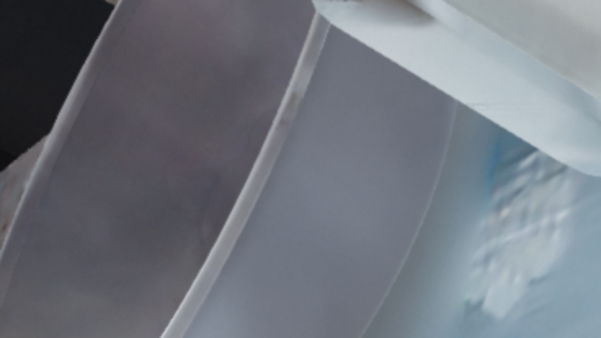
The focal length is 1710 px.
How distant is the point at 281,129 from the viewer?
0.87 m

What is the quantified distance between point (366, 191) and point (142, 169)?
44.3cm

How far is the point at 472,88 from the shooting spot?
0.64 metres

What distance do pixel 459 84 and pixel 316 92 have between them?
26.9cm

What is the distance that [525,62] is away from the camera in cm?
62.5

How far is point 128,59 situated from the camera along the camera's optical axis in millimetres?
1354

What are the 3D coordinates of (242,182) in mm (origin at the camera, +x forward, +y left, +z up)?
(1316, 45, -10)

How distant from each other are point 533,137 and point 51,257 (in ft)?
2.42

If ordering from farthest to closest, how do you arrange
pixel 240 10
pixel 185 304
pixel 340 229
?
pixel 240 10
pixel 340 229
pixel 185 304

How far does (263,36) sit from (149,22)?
9.6 cm

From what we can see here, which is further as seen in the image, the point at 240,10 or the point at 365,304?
the point at 240,10

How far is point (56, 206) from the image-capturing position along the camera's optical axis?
1.35 meters

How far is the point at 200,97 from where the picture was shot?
53.00 inches

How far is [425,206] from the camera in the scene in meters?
1.00

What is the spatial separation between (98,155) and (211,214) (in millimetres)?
106

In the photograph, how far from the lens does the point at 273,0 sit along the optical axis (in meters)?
1.30

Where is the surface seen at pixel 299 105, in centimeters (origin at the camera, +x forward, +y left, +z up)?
(86.9, 0.0, 3.2)

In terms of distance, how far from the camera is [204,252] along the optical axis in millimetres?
1311

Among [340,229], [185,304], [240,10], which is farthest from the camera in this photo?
[240,10]

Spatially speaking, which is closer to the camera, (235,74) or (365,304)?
(365,304)

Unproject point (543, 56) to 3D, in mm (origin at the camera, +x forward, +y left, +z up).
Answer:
(656, -93, 43)

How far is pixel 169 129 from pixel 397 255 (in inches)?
16.23
